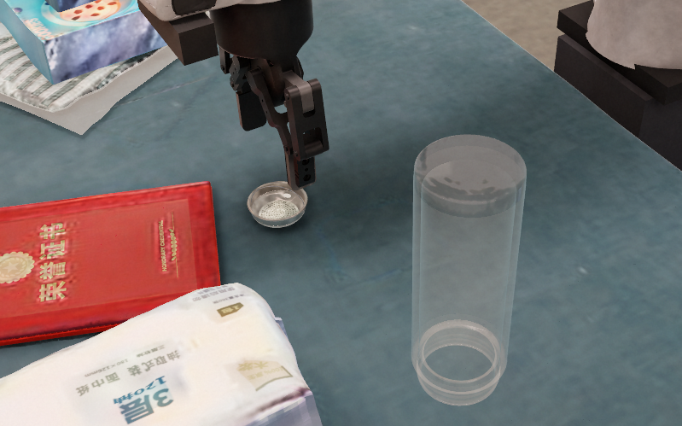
By my estimate, the small metal strainer near (292,205) is 85cm from the camera.
Relative to the camera, the clear cylindrical container near (453,256) sits at a depth of 58cm.
Relative to the camera, the red certificate booklet near (11,271) sits at a depth of 79cm.
Comparing the point at (164,37) and the point at (574,28), the smaller distance from the camera belongs to the point at (164,37).
The point at (126,142) lies at roughly 93cm from the camera.
Between the striped cloth package near (17,80) and the point at (584,213), the lens is nearest to the point at (584,213).
